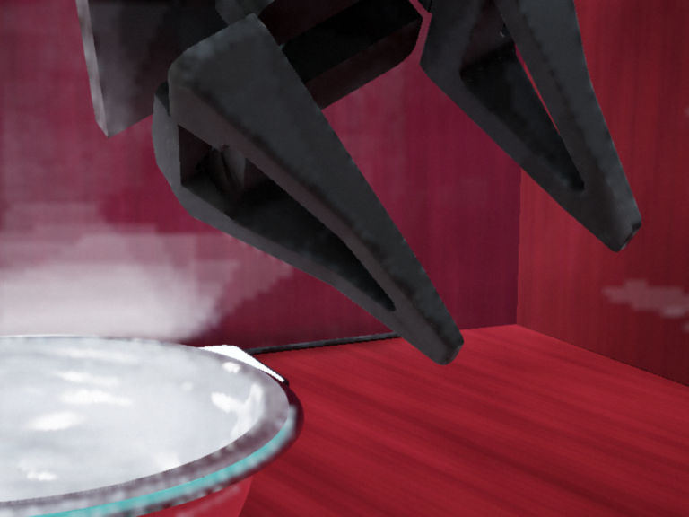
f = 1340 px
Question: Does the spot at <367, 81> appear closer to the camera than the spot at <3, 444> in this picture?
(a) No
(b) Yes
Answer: b

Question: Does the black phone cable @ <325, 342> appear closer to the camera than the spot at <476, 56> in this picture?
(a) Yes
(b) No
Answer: b

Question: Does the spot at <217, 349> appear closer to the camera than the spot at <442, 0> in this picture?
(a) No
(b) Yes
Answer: a

